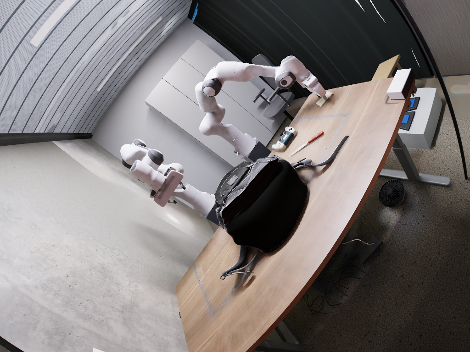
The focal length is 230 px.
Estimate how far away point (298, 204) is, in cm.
78.4
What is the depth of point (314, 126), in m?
1.06
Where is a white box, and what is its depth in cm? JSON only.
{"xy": [400, 89], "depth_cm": 62.2}
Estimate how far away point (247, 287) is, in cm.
77.2
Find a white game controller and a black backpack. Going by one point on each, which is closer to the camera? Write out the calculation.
White game controller: at (291, 131), depth ≈ 115.3 cm
Black backpack: at (279, 200), depth ≈ 78.3 cm
Depths: 78.3 < 115.3
Answer: black backpack
